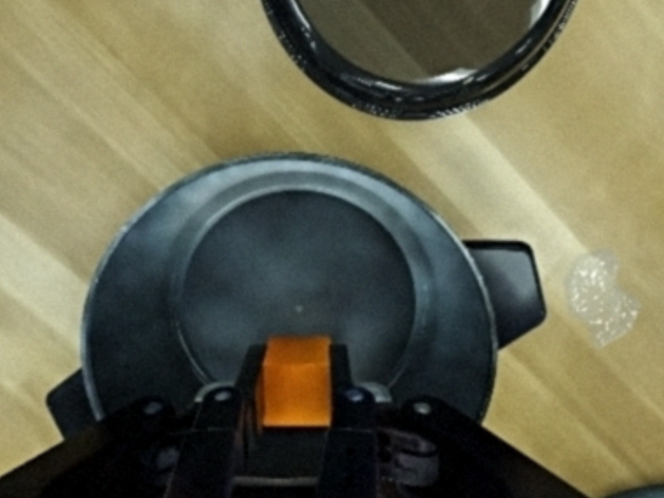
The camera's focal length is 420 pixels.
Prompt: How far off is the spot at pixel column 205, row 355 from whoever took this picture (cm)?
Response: Approximately 18.2 centimetres.

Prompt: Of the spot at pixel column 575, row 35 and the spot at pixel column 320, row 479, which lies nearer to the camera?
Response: Closer: the spot at pixel column 320, row 479

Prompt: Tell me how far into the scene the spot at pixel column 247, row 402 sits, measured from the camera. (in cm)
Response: 12.6 centimetres from the camera.

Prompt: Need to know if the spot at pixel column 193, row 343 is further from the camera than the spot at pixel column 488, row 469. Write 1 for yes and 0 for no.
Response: 1

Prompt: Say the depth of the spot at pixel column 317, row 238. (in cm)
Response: Roughly 17.5 centimetres.

